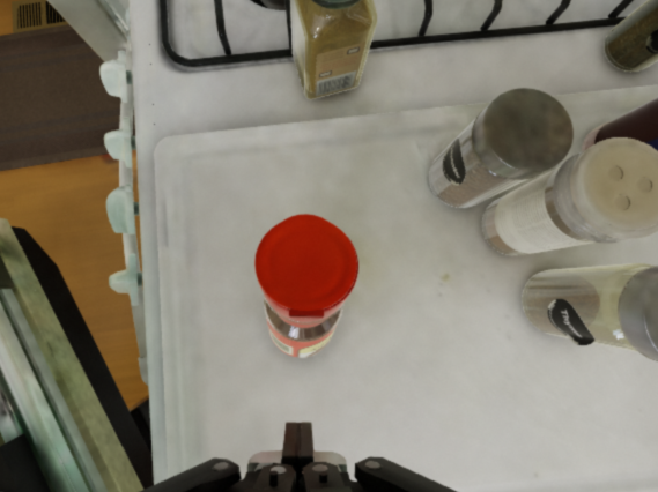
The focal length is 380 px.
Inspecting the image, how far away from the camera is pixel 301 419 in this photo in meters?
0.26

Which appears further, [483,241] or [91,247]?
[91,247]

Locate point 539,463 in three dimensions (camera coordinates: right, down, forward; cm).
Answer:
(13.7, 14.2, 26.5)

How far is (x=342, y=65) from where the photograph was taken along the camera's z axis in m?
0.28

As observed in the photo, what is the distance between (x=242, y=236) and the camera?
27.1 centimetres

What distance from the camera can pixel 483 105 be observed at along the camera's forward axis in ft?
0.95

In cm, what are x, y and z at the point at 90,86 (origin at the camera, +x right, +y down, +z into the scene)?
(-84.1, -56.6, 124.3)

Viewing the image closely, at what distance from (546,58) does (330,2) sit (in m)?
0.23

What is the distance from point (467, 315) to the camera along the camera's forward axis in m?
0.27

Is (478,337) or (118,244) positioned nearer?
(478,337)

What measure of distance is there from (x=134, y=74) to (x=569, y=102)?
14.08 inches

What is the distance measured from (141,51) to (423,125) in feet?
0.83

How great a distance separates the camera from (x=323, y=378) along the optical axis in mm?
264

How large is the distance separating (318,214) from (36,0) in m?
1.71

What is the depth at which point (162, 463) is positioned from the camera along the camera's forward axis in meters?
0.29

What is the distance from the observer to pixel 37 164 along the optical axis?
1.22 metres

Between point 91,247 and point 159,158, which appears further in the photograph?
point 91,247
